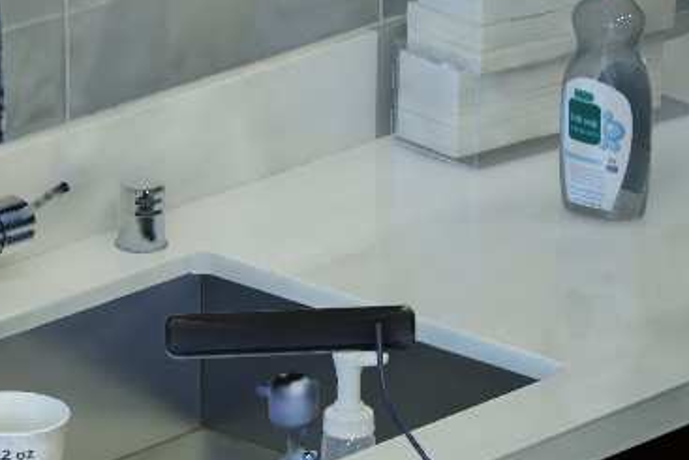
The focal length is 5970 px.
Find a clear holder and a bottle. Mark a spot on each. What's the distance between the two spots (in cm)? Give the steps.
Clear holder: pixel (513, 107), depth ≈ 528.5 cm
Bottle: pixel (607, 94), depth ≈ 511.4 cm
Gap across the image ≈ 6.8 cm
Depth gap = 528.5 - 511.4 = 17.1 cm
Straight-line distance = √(gap across the image² + depth gap²) = √(6.8² + 17.1²) = 18.4 cm
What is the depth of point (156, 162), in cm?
515.8
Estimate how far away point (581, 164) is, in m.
5.15
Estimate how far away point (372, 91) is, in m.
5.35
